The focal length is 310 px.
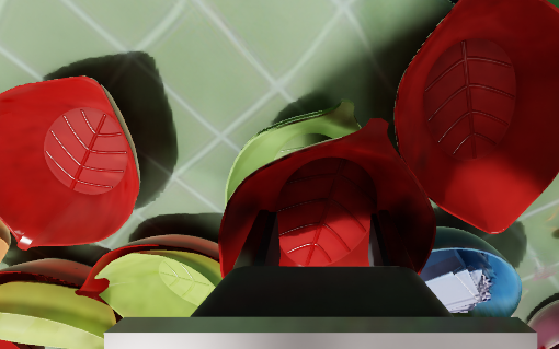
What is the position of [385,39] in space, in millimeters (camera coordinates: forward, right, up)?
(127, 45, 57)

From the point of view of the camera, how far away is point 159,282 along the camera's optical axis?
221 millimetres

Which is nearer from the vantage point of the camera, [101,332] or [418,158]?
[418,158]

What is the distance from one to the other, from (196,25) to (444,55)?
0.106 m

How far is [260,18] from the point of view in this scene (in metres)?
0.132

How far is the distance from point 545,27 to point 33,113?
8.61 inches

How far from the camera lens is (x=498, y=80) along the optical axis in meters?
0.124

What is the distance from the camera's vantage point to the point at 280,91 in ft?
0.486

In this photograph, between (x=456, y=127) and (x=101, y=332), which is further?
(x=101, y=332)

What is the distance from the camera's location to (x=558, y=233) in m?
0.165

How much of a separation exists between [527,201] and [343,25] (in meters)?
0.115

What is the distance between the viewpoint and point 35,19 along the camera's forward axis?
150 millimetres

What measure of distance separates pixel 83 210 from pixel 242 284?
0.640ft

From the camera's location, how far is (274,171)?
10.6 cm

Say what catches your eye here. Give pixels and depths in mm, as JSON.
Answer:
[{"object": "yellow-green leaf bowl", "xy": [45, 302], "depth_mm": 202}, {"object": "red leaf bowl", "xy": [59, 152], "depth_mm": 186}]

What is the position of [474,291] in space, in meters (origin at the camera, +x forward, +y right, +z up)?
(0.157, 0.105, -0.063)

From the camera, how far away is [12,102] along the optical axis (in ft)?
0.502

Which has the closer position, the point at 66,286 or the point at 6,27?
the point at 6,27
